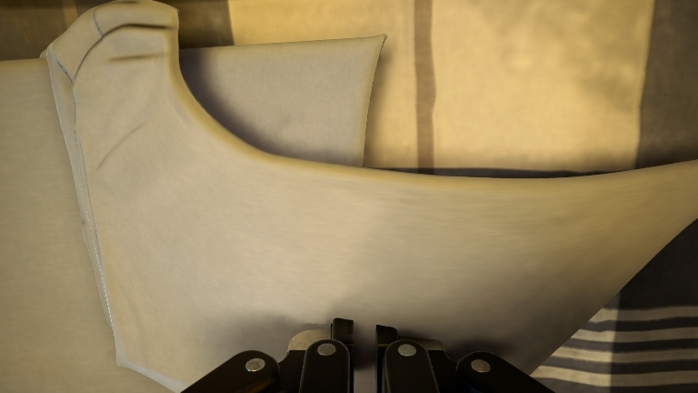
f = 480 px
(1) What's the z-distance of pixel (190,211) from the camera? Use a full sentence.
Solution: The camera is separated from pixel (190,211) by 151 mm.
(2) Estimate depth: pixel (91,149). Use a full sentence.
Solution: The estimated depth of pixel (91,149) from the camera is 160 mm.
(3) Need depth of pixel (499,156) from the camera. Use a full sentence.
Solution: The range from the camera to pixel (499,156) is 189 mm.
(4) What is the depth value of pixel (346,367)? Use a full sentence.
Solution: The distance from the camera to pixel (346,367) is 121 mm.
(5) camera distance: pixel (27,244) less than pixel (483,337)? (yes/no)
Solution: No
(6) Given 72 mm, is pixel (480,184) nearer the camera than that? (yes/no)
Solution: No
